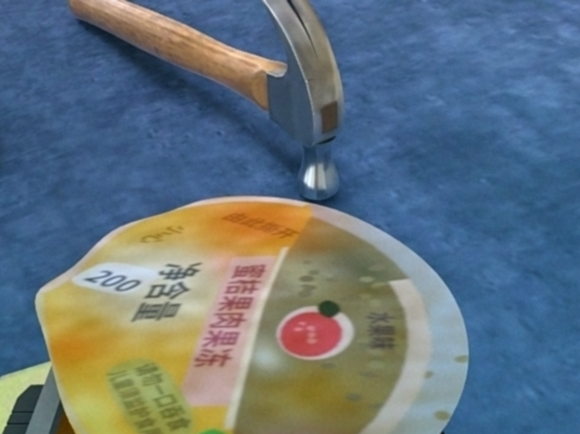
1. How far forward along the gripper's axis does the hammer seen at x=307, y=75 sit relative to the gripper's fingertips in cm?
15.6
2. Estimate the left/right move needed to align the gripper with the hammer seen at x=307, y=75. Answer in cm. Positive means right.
3.9
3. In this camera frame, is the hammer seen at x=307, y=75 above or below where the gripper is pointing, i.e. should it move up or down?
up
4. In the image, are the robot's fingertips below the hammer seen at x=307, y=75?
yes
